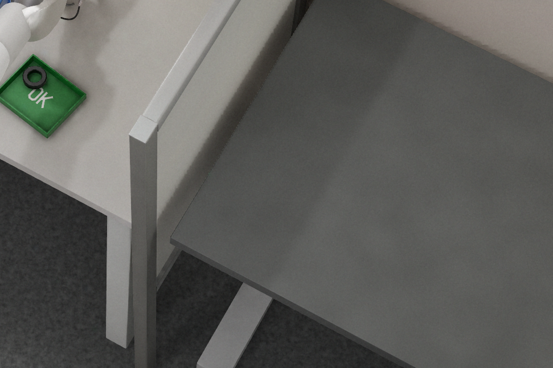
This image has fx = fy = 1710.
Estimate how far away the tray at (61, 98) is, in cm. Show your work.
Actual size ≈ 12.8 cm
Opposite edges: (12, 74), (67, 117)
Size in pixels = √((67 − 12)² + (117 − 74)²) = 70 px
Distance = focal length × actual size / size in pixels = 1710 × 12.8 / 70 = 312.7 cm
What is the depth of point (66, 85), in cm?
298.7
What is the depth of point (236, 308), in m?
3.57
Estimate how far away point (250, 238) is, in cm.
287.9
